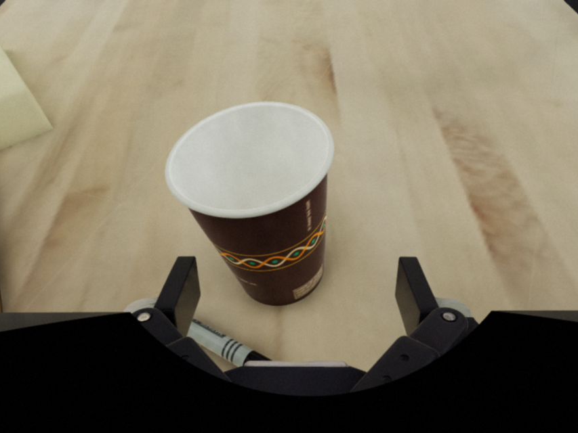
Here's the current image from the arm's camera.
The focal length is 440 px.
Query: I want to know how far the grey marker seen at 223,344 is from the camera.
Result: 26.3 cm
Query: Okay, pixel 135,18 versus the cup seen at 225,174: which one's closer to the camera?
Result: The cup seen at 225,174
Query: Tell me which of pixel 296,142 and pixel 123,280 sits nearer to the lens.
Result: Pixel 296,142
Query: Camera-to-pixel 285,257 range?
Result: 24.1 cm
Query: Range to pixel 382,287?
Result: 28.6 cm
